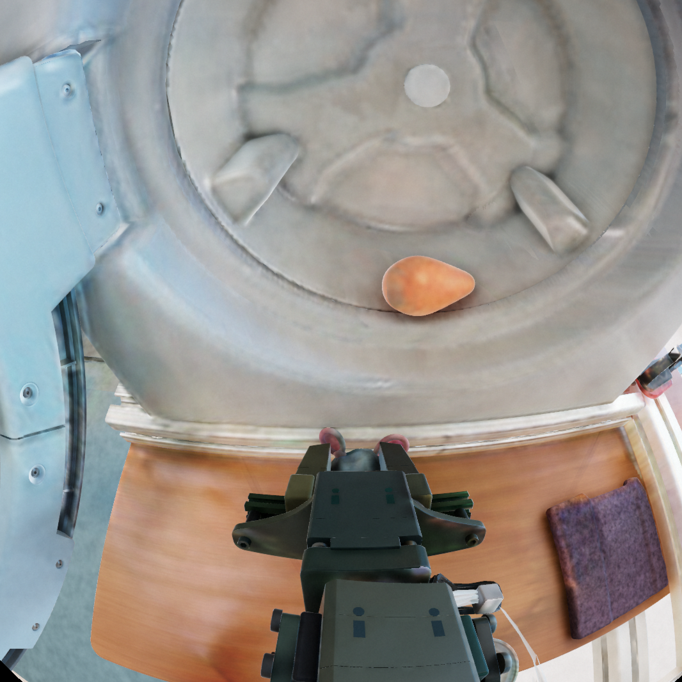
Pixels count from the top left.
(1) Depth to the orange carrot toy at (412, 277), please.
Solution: 6.2 inches
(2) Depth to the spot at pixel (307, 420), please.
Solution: 7.7 inches
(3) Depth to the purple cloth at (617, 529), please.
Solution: 6.4 inches
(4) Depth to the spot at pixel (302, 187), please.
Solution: 7.5 inches
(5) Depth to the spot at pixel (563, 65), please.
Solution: 4.8 inches
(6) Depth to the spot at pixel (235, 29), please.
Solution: 4.3 inches
